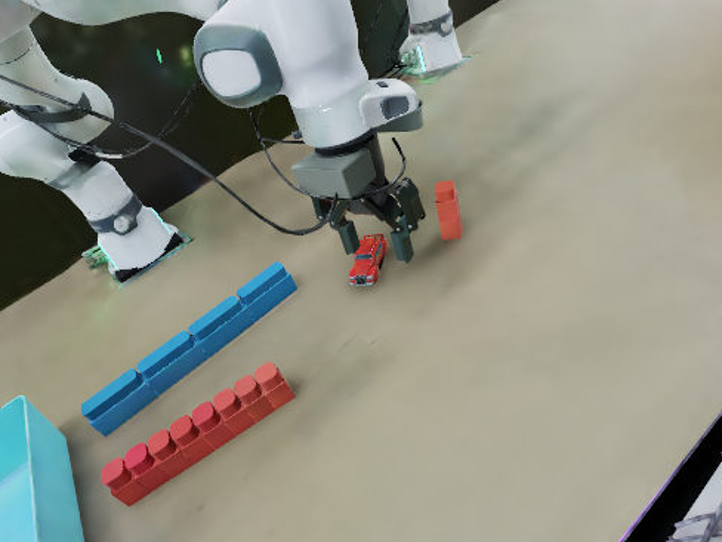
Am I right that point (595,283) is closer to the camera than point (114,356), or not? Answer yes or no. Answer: yes
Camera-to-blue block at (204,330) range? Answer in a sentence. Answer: The distance between the lens and the blue block at (204,330) is 69.0 cm.
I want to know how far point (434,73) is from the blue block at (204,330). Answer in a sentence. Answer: A straight line from point (434,73) to the blue block at (204,330) would be 107.3 cm long.
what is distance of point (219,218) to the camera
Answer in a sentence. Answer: Seen from the camera, point (219,218) lies at a depth of 107.1 cm.
